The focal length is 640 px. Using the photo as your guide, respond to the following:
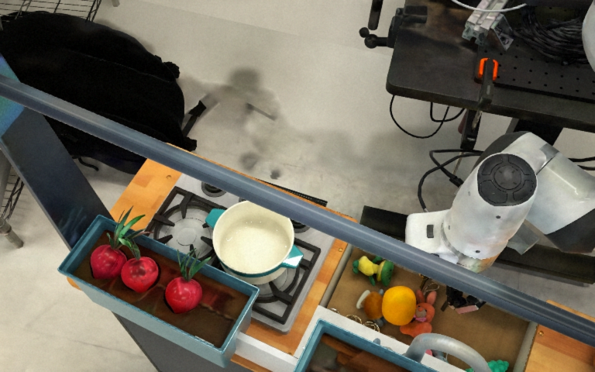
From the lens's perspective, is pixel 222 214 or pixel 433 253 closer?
pixel 433 253

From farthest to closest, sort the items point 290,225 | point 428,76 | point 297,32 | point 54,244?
point 297,32 → point 54,244 → point 428,76 → point 290,225

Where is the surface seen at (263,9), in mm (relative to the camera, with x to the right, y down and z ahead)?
(-115, -585, 2122)

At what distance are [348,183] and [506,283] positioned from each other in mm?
493

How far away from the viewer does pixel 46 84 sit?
68.76 inches

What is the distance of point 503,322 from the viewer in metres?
1.080

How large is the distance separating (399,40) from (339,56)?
3.013ft

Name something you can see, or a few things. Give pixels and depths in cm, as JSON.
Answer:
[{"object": "grey curved tube", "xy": [475, 359], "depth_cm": 75.6}, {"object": "salmon pink toy", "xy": [422, 316], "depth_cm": 106.1}, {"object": "radish", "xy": [106, 267], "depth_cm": 86.8}, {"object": "plush frog", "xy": [372, 269], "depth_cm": 110.6}]

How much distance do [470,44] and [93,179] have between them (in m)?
1.139

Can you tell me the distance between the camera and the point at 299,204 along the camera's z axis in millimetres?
539

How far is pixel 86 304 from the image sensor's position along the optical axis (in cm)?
161.5

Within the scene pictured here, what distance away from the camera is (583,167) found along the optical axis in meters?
0.954

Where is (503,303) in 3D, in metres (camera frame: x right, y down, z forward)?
(0.163, 0.093, 0.505)

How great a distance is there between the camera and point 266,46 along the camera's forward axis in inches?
80.42

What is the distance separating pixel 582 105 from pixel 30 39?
59.14 inches

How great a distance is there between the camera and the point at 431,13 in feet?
3.754

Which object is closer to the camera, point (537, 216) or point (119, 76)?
point (537, 216)

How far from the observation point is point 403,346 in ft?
3.208
